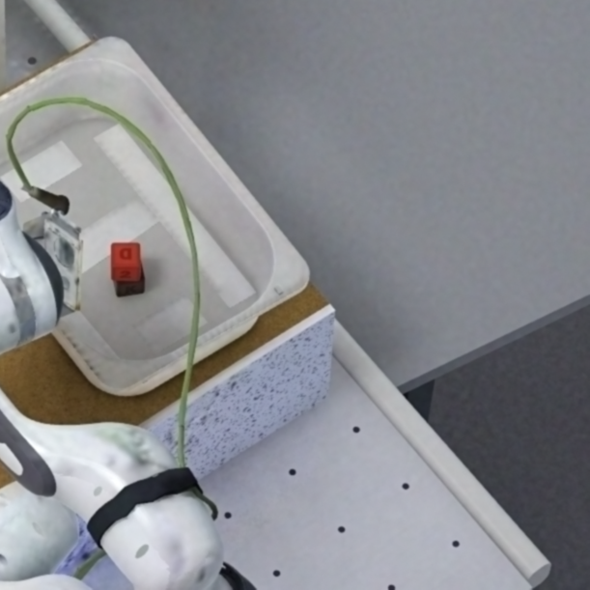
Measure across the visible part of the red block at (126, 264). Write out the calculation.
Actual size: about 4.5 cm
Edges: (126, 242), (126, 280)
Apparent size = 280 - 242 = 38 px
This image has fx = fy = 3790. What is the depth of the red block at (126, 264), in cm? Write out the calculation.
Distance = focal length * actual size / apparent size = 3790 * 4.5 / 38 = 448.8 cm
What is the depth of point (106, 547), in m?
3.801
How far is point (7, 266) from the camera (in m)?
3.875
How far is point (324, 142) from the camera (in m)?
4.820
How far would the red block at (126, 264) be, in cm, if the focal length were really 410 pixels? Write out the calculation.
Distance = focal length * actual size / apparent size = 410 * 4.5 / 38 = 48.6 cm
